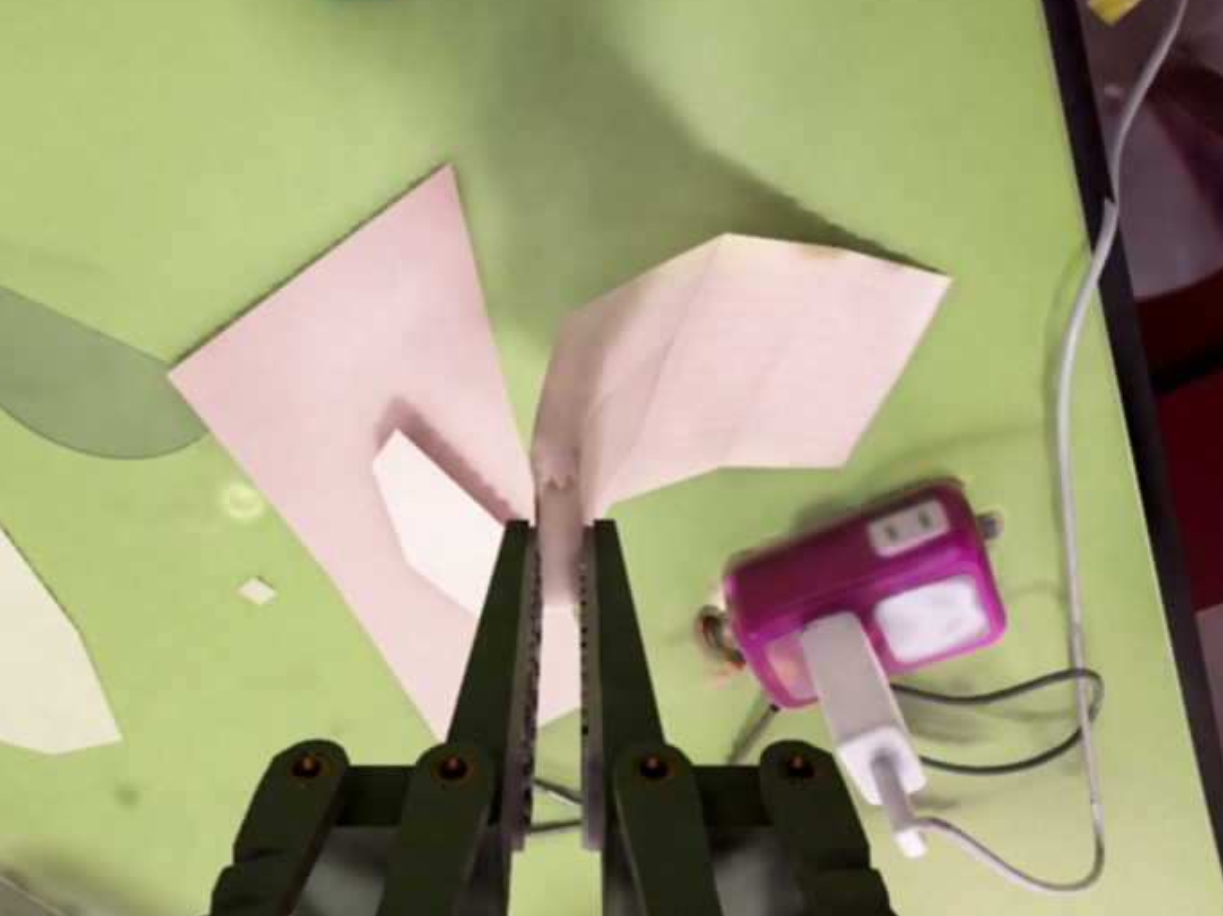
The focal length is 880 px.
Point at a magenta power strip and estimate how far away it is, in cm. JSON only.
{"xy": [908, 588], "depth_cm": 33.1}
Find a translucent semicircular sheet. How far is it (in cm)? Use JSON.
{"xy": [78, 400], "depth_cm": 31.8}
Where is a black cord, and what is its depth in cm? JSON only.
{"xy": [929, 698], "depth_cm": 36.6}
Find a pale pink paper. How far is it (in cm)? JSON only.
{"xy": [745, 334], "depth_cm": 27.9}
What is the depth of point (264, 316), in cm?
29.5
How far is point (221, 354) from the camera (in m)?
0.30
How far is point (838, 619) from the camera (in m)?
0.33
